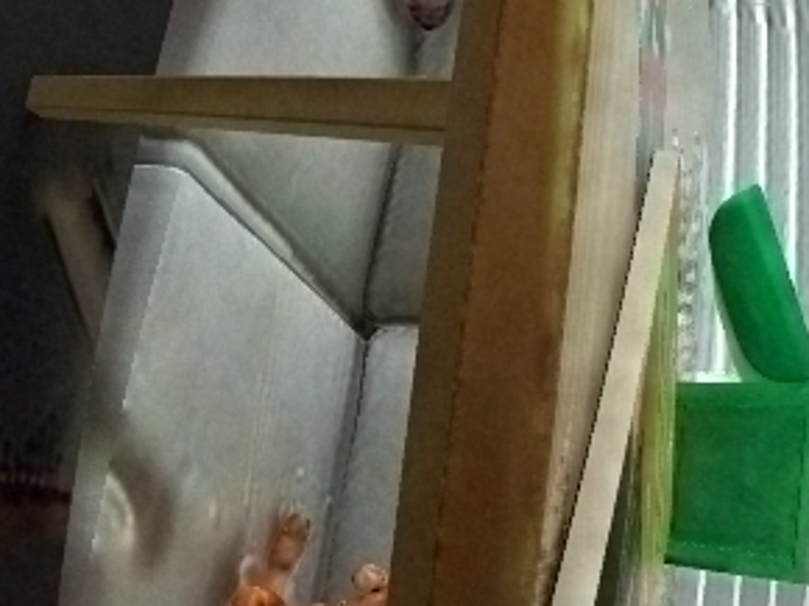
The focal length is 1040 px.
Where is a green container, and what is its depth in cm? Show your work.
Position in the image: (760, 420)
Endpoints: (734, 574), (769, 210)
Size in the image = sqrt((769 - 734)^2 + (574 - 210)^2) = 366 px
Actual size: about 14.0 cm
Depth = focal length * actual size / size in the image = 1040 * 14.0 / 366 = 39.8 cm
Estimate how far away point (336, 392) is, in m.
1.416
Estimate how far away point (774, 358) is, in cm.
38.1
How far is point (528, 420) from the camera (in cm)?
13.4
